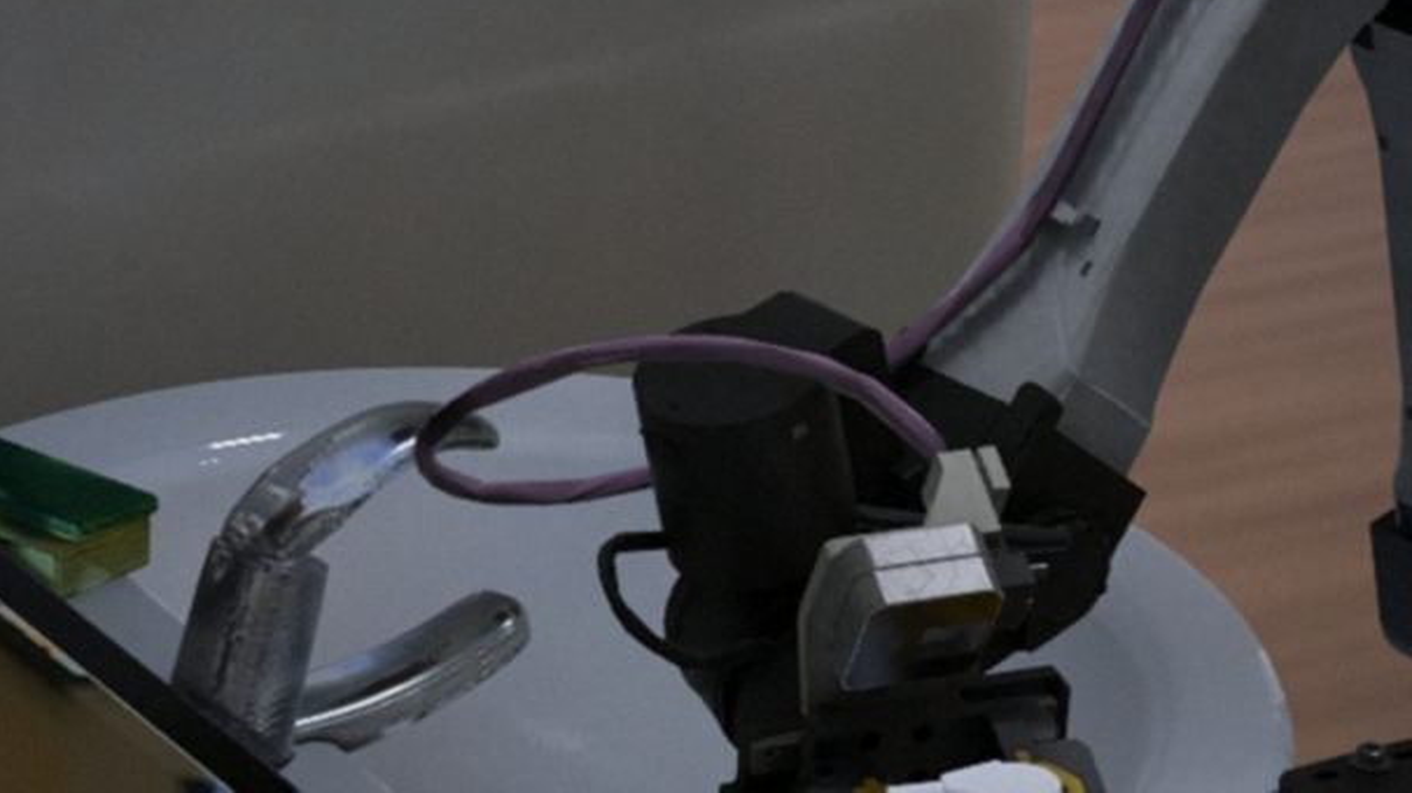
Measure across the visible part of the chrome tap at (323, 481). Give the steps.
Physical size ≈ 8.8 cm
Edge pixels: (243, 550), (416, 401)
Apparent size = √((416 - 243)² + (550 - 401)²) = 228 px
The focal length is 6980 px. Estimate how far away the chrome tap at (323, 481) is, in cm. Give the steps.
Depth = focal length · physical size / apparent size = 6980 · 8.8 / 228 = 269.4 cm
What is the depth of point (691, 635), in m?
2.03
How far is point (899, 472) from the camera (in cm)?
201.9
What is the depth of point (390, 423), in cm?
253.9
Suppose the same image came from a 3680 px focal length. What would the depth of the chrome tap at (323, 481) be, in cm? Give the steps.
Depth = focal length · physical size / apparent size = 3680 · 8.8 / 228 = 142.0 cm
